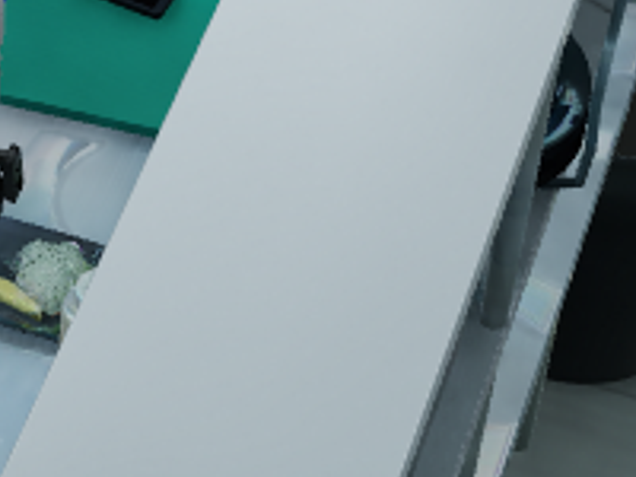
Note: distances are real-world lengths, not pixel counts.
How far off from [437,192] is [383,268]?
9.1 cm

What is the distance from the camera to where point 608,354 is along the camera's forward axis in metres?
5.068

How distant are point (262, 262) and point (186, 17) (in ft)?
4.933

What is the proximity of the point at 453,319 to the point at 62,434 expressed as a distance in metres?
0.314

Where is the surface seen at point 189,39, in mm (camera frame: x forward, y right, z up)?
(4278, -147, 227)

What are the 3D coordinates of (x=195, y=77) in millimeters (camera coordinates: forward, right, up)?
(2943, -96, 126)

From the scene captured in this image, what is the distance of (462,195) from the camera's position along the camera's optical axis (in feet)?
9.478

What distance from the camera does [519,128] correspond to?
2940 millimetres

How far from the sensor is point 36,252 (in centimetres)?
402.9

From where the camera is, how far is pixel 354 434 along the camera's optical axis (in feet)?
8.950

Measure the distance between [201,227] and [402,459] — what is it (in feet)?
0.847

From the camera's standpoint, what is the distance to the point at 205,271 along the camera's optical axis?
2.815m

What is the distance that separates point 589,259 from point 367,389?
7.049ft

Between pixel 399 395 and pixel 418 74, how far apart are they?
1.069 ft

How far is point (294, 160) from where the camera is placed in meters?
2.896

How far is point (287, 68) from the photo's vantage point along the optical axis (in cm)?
295.9

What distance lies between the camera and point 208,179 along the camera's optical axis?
9.433 feet

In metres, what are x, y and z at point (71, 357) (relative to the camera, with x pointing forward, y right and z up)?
(2.750, -0.181, -0.087)
